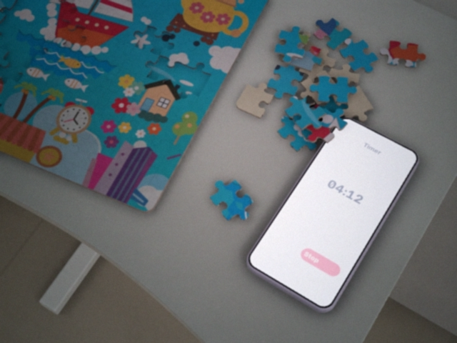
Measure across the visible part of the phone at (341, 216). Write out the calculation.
Real size ≈ 8.1 cm
Opposite edges: (292, 187), (375, 237)
Size in the image = √((375 - 292)² + (237 - 187)²) = 97 px
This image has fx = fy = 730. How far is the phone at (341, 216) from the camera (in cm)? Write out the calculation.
Distance = focal length × real size / size in the image = 730 × 8.1 / 97 = 61.0 cm
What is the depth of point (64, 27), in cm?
72.5
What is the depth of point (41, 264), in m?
1.43
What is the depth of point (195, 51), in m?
0.70
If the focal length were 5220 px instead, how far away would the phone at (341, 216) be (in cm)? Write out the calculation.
Distance = focal length × real size / size in the image = 5220 × 8.1 / 97 = 435.9 cm
